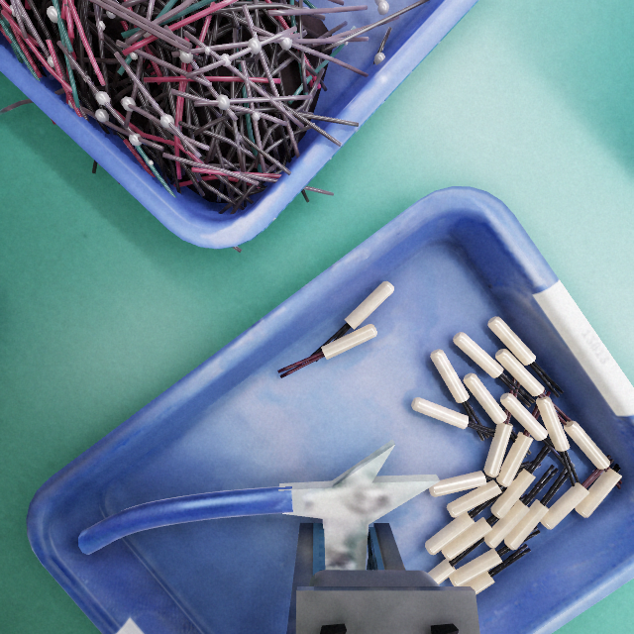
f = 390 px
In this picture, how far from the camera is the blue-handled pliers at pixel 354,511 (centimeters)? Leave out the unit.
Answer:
14.2
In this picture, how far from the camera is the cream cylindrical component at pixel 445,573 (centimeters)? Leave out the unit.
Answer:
16.5
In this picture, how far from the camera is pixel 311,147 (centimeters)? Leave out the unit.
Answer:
13.6
